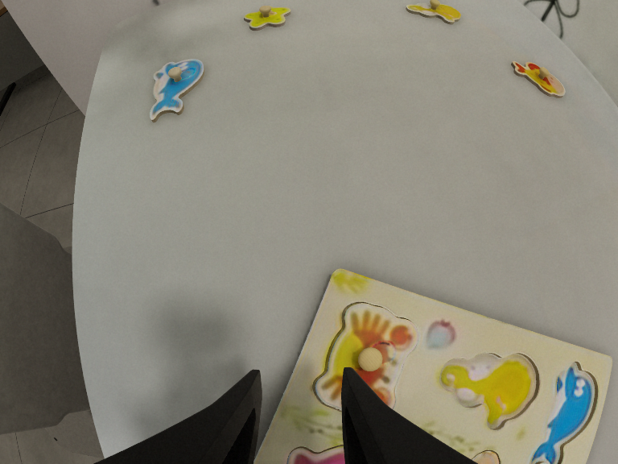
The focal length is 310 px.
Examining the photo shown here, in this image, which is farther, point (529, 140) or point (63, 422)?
point (63, 422)

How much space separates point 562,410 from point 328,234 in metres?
0.20

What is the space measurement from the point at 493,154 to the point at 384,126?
3.43 inches

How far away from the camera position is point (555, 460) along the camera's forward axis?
11.6cm

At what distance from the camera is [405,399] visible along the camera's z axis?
0.14m

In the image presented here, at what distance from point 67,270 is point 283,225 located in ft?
0.79

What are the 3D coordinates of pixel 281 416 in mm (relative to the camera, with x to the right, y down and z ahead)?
(-14, 92, 137)

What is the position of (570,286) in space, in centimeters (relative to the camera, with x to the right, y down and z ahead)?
(18.4, 3.8, 16.2)

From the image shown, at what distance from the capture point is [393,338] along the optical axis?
15.1 centimetres

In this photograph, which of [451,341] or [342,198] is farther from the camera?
[342,198]

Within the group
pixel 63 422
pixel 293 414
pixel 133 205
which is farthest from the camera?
pixel 63 422

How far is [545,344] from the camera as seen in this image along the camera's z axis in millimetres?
143

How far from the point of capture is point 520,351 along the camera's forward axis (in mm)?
143

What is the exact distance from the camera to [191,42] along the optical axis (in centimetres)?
25.6

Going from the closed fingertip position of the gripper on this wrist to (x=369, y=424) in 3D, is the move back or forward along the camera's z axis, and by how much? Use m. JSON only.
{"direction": "back", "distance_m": 0.046}

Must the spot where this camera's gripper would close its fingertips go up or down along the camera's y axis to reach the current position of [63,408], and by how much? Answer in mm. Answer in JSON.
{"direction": "down", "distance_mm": 102}

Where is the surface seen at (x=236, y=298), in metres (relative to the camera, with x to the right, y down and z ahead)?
(-0.040, 0.037, 0.167)

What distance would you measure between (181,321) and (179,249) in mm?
44

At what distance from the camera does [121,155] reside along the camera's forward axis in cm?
20.6

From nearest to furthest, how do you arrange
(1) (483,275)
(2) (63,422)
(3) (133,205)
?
1. (1) (483,275)
2. (3) (133,205)
3. (2) (63,422)

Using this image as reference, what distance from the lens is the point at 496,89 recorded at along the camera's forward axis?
0.23 m

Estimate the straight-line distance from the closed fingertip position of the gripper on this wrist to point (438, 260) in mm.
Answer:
111

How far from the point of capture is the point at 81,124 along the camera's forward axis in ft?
3.95

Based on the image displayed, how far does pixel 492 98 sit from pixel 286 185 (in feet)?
0.65

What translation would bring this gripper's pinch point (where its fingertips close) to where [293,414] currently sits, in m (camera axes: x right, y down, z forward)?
(-0.005, 0.036, 0.032)

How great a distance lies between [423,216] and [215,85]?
19.0 cm

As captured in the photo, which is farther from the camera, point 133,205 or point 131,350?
point 133,205
